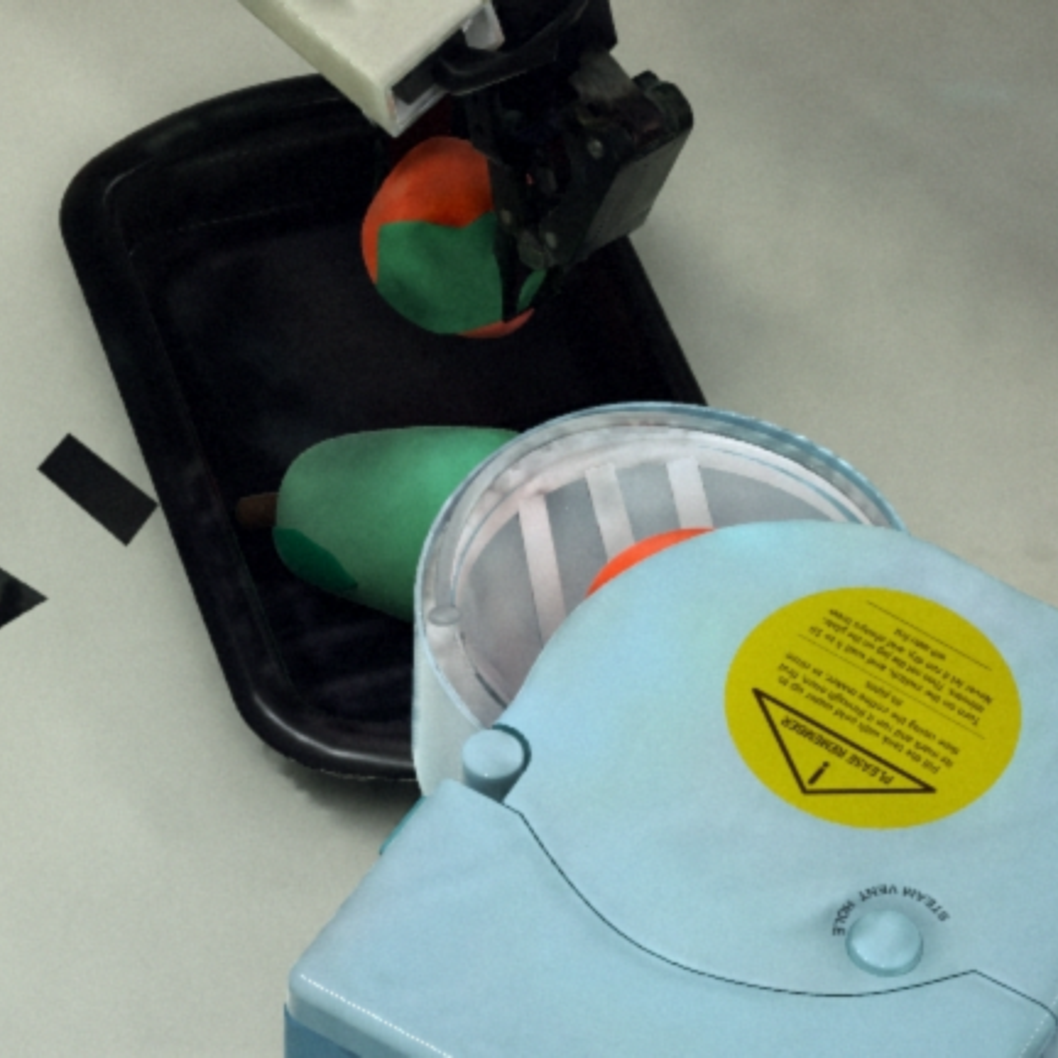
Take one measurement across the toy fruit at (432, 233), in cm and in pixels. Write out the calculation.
Physical span: about 5.2 cm
Edges: (408, 154), (464, 335)
Span in the image = sqrt((464 - 408)^2 + (335 - 154)^2) = 189 px
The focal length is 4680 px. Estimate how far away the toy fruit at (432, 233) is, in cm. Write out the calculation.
Depth = focal length * physical span / span in the image = 4680 * 5.2 / 189 = 128.8 cm
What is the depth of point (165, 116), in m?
1.357
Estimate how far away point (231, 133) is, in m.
1.354
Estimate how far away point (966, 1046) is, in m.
0.942
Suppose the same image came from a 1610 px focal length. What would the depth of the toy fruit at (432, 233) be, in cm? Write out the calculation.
Depth = focal length * physical span / span in the image = 1610 * 5.2 / 189 = 44.3 cm
